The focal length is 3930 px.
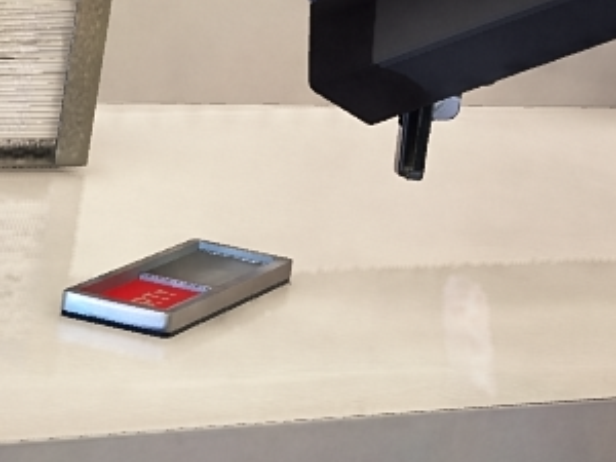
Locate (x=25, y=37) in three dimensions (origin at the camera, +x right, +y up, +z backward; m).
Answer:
(-0.142, 0.097, -1.979)

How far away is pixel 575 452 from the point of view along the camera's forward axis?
5.485ft

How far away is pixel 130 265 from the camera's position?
173.8 cm

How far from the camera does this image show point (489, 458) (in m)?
1.63

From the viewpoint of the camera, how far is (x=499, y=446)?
1.64m

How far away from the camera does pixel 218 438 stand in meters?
1.51

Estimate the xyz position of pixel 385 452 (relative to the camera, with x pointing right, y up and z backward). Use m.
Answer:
(0.031, -0.089, -1.584)

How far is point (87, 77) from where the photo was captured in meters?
2.01

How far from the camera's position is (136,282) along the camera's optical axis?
1.74 m

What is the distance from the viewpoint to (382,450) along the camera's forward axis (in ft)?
5.20

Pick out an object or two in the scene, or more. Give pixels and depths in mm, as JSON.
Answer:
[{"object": "dirty sign", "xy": [228, 278], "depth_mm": 1766}]
